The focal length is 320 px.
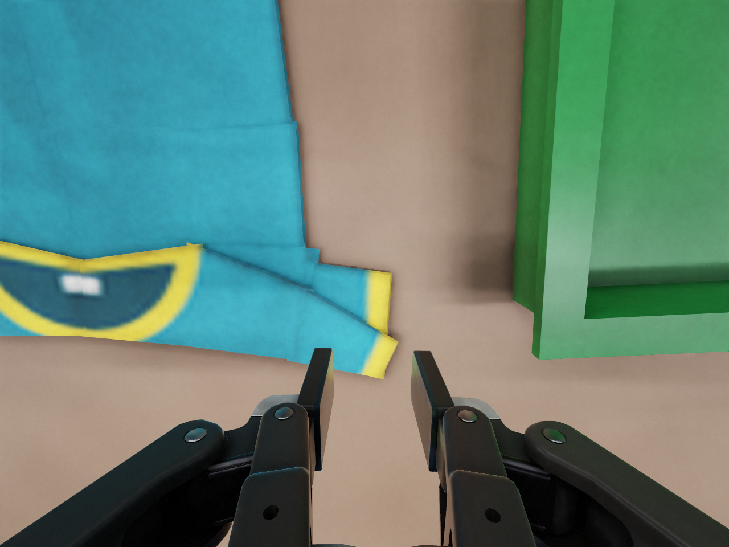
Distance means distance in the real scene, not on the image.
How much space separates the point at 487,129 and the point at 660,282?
0.16 meters

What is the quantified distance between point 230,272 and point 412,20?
19.7cm

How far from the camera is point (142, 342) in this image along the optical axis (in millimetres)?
237

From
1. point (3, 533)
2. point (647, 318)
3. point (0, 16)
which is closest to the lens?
point (647, 318)

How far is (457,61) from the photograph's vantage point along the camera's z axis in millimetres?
197

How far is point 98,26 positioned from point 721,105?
38.7cm

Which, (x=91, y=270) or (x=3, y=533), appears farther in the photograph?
(x=3, y=533)

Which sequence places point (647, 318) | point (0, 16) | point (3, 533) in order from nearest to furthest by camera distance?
point (647, 318) < point (0, 16) < point (3, 533)

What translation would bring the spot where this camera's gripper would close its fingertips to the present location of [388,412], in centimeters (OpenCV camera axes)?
(1.6, 6.9, 12.0)

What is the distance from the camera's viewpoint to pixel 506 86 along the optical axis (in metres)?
0.20

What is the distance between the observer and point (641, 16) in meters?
0.19

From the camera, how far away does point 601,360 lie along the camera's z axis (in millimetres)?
238

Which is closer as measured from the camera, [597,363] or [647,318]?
[647,318]

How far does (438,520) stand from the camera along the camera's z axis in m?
0.27

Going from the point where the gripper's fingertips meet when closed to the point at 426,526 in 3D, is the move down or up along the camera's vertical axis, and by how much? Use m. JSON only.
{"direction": "down", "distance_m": 0.176}

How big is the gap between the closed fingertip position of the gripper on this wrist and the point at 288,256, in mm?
117

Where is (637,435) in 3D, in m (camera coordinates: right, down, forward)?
(0.217, 0.129, 0.251)

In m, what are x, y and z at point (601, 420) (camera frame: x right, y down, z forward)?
(0.186, 0.116, 0.248)

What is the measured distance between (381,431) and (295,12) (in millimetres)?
296

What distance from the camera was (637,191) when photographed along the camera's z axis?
208mm

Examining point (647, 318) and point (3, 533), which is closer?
point (647, 318)

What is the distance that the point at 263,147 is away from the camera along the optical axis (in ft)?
0.67

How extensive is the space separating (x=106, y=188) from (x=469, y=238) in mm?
247

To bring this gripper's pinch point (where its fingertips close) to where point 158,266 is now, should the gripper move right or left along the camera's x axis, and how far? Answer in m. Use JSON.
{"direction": "left", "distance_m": 0.144}

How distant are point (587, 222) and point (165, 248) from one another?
0.825 feet

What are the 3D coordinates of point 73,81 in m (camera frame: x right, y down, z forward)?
(-0.181, -0.120, 0.196)

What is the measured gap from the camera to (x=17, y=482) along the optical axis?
26.2 centimetres
